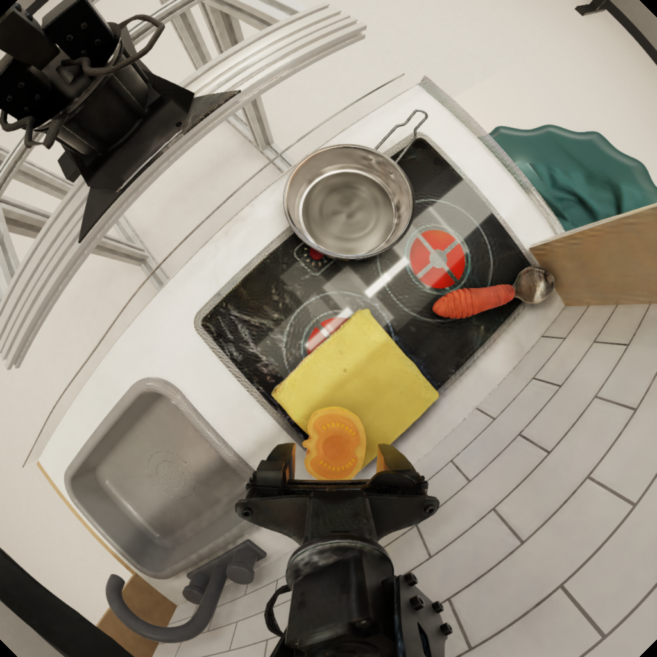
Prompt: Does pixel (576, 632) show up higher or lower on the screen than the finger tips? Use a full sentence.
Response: In the image, pixel (576, 632) appears lower than the finger tips.

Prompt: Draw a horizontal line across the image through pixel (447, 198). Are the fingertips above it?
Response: No.

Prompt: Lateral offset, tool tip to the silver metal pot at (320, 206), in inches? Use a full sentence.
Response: The horizontal offset in the image from the tool tip to the silver metal pot at (320, 206) is 0.4 in left.

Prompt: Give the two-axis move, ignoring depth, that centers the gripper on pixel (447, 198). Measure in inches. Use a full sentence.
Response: To line the gripper up with pixel (447, 198), it should move 4.0 in right and 8.0 in up.

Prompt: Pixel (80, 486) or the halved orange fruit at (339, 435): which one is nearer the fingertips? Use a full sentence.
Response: Weighing pixel (80, 486) against the halved orange fruit at (339, 435), the one closer to the hand is the halved orange fruit at (339, 435).

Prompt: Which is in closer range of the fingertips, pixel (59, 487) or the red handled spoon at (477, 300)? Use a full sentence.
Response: Measured against pixel (59, 487) and the red handled spoon at (477, 300), the gripper tips sit closer to the red handled spoon at (477, 300).

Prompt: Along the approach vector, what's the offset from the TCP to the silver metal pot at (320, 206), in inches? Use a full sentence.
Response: Along the gripper's pointing direction, the silver metal pot at (320, 206) lies ahead of the fingertips by 1.9 in.

